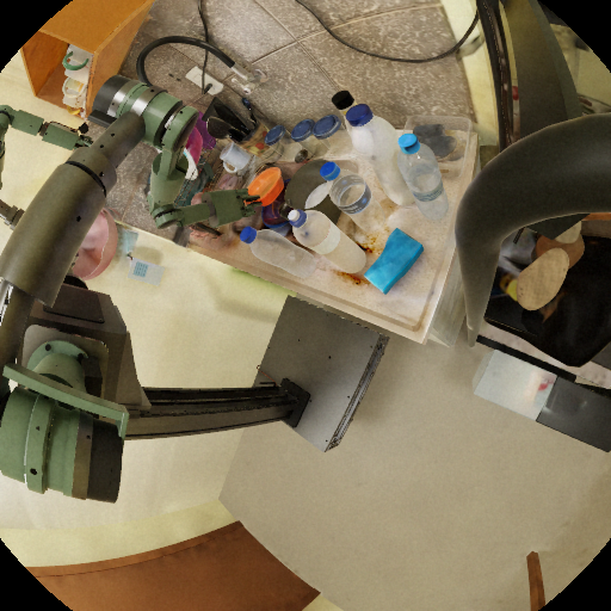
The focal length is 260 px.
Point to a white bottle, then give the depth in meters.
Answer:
[326,245], 0.452 meters

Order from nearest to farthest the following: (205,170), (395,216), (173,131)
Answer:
(173,131)
(395,216)
(205,170)

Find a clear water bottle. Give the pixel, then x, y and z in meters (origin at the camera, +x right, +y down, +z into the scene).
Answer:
[350,185], at (0.080, -0.214, 0.434)

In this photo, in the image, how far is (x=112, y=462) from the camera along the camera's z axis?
15.5 centimetres

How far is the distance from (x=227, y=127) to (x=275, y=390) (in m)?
1.09

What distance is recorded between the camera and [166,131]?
23.5 cm

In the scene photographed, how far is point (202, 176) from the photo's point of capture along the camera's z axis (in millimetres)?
1010

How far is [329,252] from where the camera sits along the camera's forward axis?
477 millimetres

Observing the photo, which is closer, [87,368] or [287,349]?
[87,368]

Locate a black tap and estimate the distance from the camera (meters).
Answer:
[223,57], 0.427 meters

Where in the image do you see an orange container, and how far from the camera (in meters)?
[264, 185], 0.876 meters

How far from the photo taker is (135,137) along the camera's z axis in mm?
214

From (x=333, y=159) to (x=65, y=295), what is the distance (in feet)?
2.60

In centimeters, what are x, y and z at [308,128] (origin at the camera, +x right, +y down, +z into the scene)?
(0.8, -50.2, 63.4)

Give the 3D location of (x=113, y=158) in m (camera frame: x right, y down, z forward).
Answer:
(-0.201, -0.155, 0.196)

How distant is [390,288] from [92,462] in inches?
21.56

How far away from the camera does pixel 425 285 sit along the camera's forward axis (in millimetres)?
488

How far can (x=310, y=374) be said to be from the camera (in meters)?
1.16

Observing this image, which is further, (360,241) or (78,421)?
(360,241)

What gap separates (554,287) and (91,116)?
2.139 ft

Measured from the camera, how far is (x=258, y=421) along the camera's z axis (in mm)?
997
